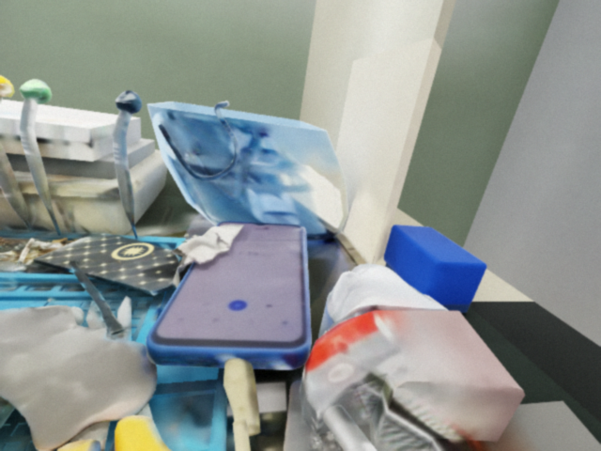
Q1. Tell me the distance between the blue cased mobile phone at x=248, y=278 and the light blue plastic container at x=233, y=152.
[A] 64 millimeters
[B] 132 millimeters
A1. B

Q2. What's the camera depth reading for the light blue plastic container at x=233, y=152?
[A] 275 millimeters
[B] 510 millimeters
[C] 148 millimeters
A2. A

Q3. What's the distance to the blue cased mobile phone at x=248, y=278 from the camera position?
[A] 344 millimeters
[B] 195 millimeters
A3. B

